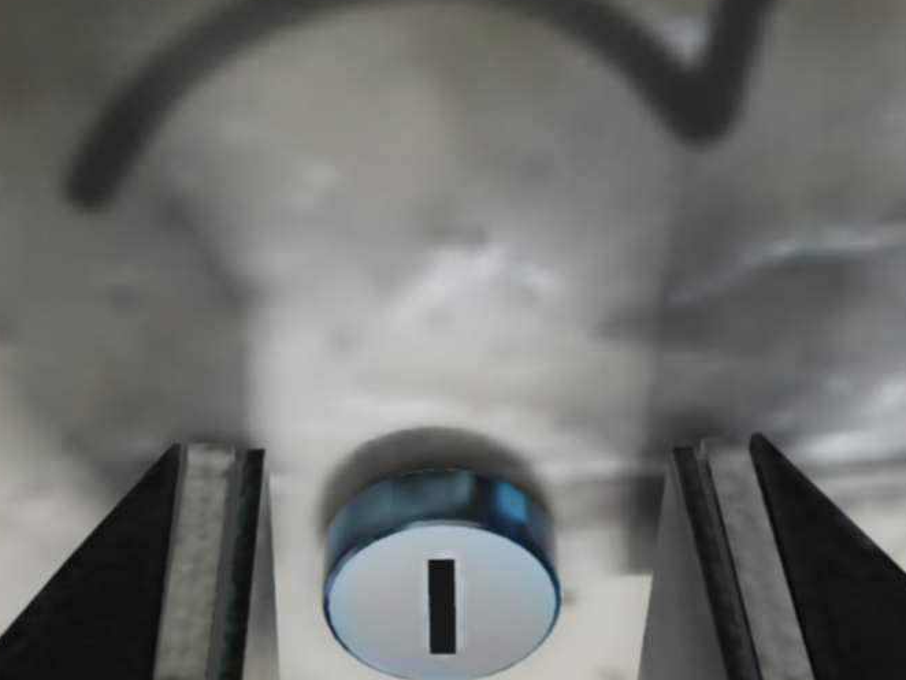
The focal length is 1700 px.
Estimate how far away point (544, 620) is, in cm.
12.2
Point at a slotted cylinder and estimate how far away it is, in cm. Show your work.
Location: (455, 598)
Edges: (321, 576), (561, 576)
Size in the image = 561 - 321 = 240 px
Real size ≈ 1.7 cm
Distance = focal length * real size / size in the image = 1700 * 1.7 / 240 = 12.0 cm
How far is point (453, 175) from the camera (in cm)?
10.7
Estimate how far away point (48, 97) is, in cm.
10.4
